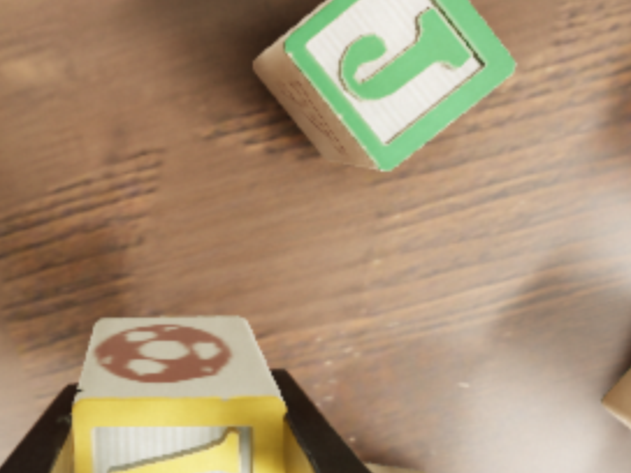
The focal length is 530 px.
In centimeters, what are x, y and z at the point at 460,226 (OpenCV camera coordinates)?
(3.0, -0.3, 14.3)

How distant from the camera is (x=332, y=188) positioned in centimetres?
13.2

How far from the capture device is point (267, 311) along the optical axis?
133 millimetres

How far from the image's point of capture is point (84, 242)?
0.12m

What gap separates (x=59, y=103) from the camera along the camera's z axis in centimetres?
10.9

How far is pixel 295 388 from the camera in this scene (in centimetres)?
9.0

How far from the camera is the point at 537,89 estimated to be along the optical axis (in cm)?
14.1

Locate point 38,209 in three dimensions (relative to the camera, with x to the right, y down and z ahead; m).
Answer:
(-0.064, -0.005, 0.112)

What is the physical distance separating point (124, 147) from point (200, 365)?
0.06 meters

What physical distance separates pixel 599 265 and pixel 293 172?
75mm

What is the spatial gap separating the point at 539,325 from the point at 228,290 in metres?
0.07

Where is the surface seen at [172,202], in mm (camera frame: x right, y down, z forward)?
(-34, -8, 121)

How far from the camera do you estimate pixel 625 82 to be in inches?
5.79

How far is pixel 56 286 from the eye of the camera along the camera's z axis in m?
0.12

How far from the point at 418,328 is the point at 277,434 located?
0.233 ft

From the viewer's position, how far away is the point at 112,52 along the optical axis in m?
0.11
